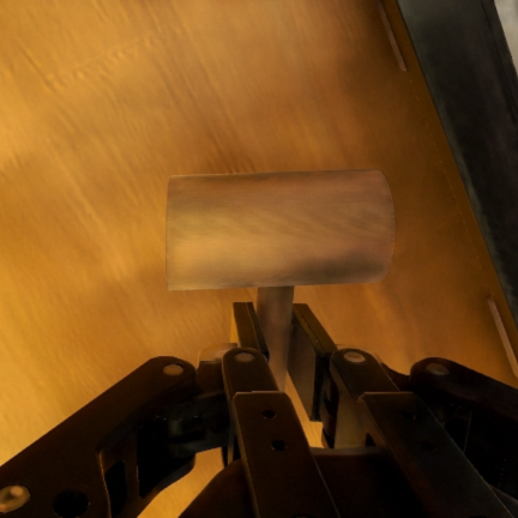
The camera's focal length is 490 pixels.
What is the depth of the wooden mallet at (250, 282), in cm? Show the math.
True size ~ 6.2 cm
Opposite edges: (166, 285), (382, 278)
Apparent size = sqrt((382 - 166)**2 + (285 - 278)**2) = 216 px
Distance from the camera = focal length * true size / apparent size = 490 * 6.2 / 216 = 14.1 cm
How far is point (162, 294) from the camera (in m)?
0.240
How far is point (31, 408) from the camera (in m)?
0.257
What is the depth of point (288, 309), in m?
0.154
